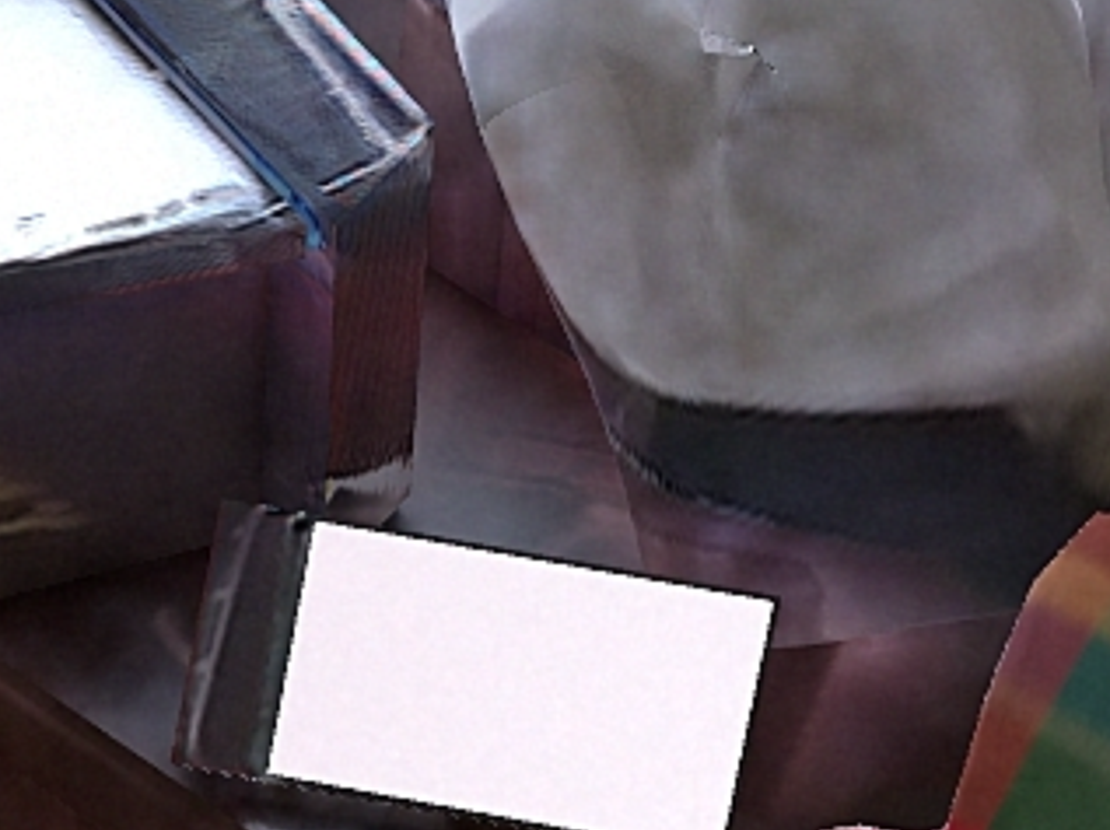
> How wide is the phone @ (677,691), so I know how far to open the claw? Reply in plain English.
That'd be about 72 millimetres.
> Need the phone @ (677,691)'s length. Reply in plain English.
148 millimetres or so.
